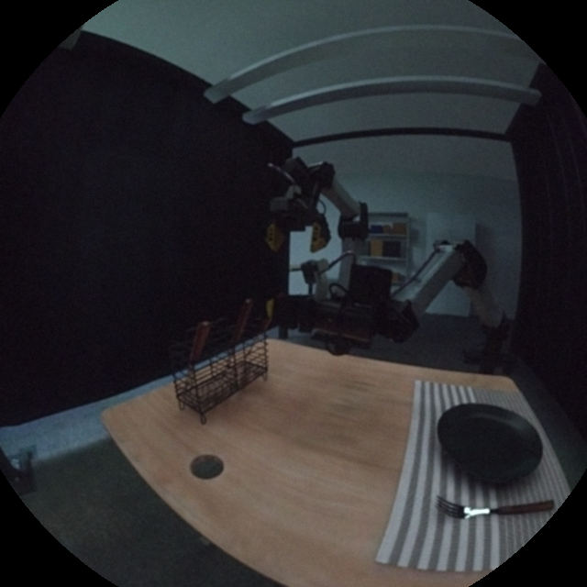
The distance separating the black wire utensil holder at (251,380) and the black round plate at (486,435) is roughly forty-seven centimetres.
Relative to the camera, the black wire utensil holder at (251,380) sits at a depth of forty-six centimetres.
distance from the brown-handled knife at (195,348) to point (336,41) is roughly one hundred forty-six centimetres
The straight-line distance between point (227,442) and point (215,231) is one hundred forty-three centimetres.
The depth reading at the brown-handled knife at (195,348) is thirty-one centimetres.
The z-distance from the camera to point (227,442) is thirty-one centimetres.
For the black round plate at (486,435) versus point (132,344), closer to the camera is the black round plate at (486,435).
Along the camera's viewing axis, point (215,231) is one hundred fifty-one centimetres out.
